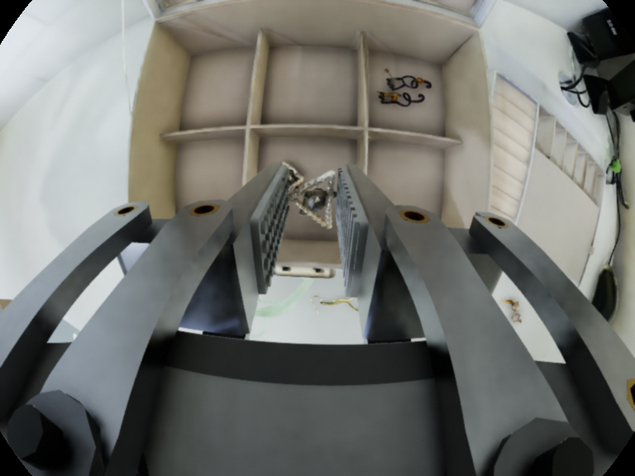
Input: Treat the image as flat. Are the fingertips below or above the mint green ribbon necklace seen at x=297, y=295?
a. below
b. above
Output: b.
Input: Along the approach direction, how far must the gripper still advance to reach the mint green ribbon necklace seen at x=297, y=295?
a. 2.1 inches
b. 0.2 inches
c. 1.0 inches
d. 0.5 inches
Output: a.
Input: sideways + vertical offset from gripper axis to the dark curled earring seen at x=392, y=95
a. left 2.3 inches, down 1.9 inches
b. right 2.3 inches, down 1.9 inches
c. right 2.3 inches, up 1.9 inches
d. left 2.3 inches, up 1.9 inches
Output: c.
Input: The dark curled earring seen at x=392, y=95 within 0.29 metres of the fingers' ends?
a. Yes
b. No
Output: a.
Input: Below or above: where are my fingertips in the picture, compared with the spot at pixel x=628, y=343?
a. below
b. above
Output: b.
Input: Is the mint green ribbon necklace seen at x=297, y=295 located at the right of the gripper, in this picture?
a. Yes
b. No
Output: b.
